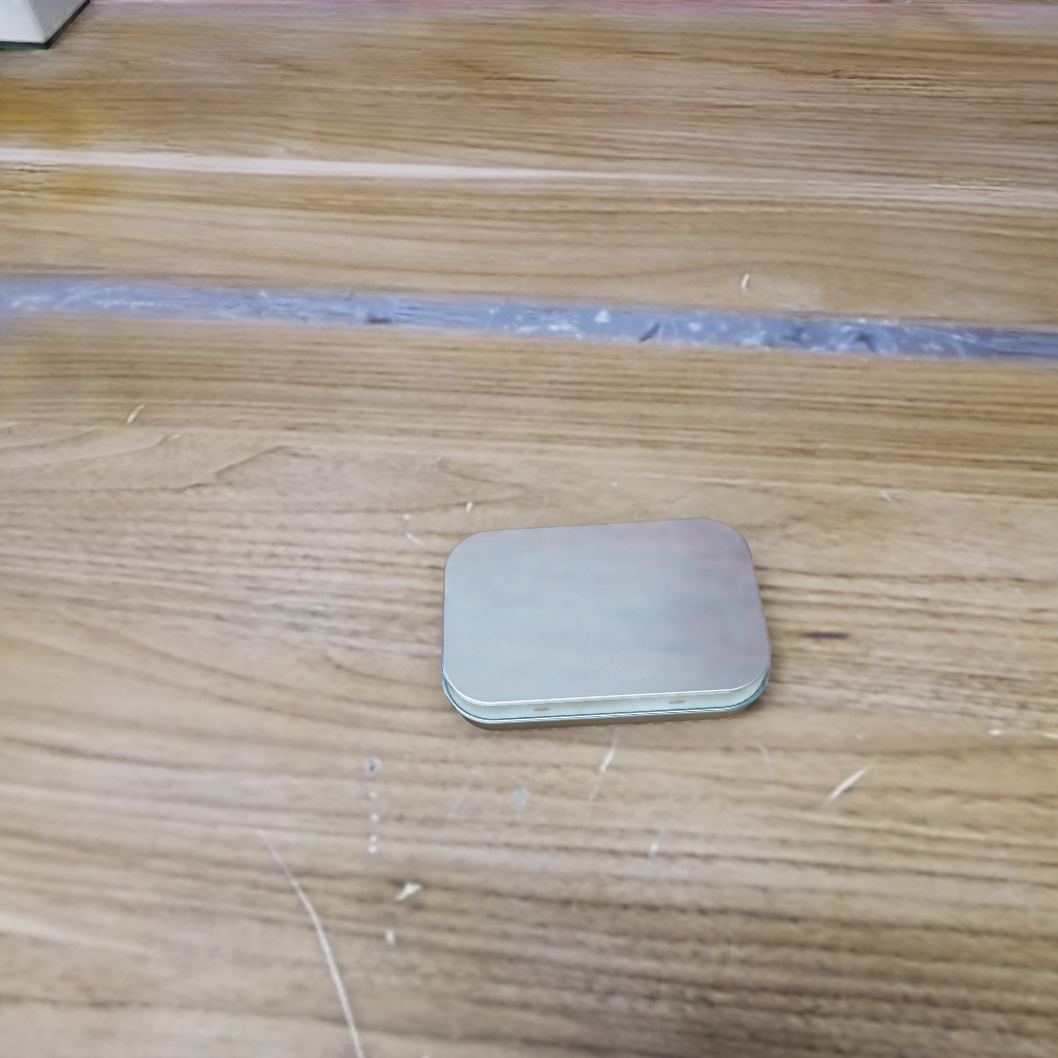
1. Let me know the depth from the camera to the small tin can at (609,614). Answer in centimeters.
26.3
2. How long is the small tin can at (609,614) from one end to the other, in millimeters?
95
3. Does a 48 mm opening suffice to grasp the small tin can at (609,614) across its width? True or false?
False
